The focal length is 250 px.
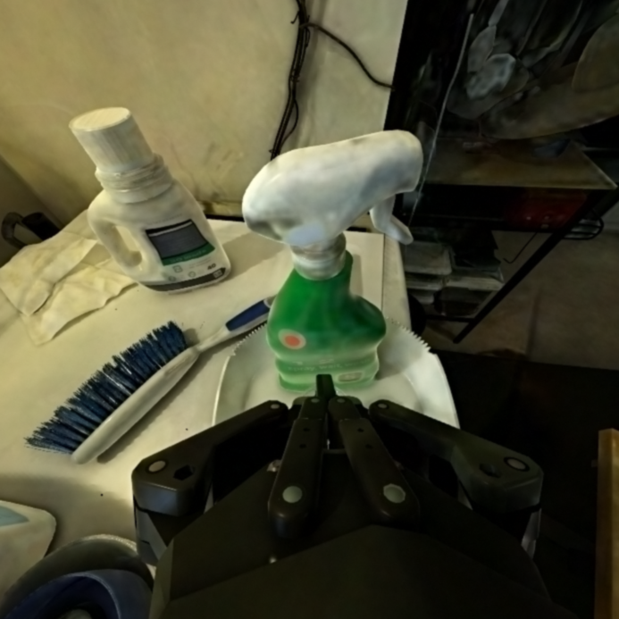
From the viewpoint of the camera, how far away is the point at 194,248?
1.161ft

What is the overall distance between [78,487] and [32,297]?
31.7 centimetres

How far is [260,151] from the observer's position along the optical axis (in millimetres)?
502

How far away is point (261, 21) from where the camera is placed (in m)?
0.35

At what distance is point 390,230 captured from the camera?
0.14 metres

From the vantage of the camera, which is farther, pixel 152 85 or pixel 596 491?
pixel 596 491

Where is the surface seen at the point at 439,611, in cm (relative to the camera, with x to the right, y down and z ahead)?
(1.3, 3.0, 2.6)

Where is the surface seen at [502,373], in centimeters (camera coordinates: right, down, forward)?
(102.4, 33.8, 133.1)

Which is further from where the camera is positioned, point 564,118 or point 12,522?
point 564,118

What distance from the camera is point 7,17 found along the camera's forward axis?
40.2 centimetres

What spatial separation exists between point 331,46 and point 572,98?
63.3cm

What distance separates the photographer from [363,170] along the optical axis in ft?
0.33

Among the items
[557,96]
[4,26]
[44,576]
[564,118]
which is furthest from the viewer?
[557,96]

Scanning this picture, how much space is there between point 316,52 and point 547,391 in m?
1.69

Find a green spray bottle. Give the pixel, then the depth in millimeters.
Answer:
[302, 313], 177 millimeters

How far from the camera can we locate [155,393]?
0.30 meters

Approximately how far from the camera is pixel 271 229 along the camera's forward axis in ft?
0.40

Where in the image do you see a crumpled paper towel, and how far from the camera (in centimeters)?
(71,296), 40.3 centimeters

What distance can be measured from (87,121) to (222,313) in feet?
0.82
